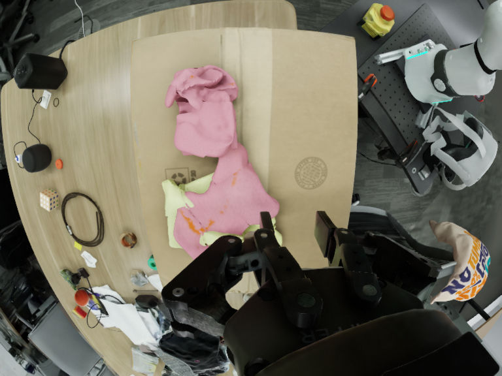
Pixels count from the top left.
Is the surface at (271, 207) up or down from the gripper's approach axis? Down.
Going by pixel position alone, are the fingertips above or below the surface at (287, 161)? Below.
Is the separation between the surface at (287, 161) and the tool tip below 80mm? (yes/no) No.
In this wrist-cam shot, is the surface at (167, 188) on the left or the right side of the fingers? Left.
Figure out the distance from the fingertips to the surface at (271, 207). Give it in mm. About 136mm.
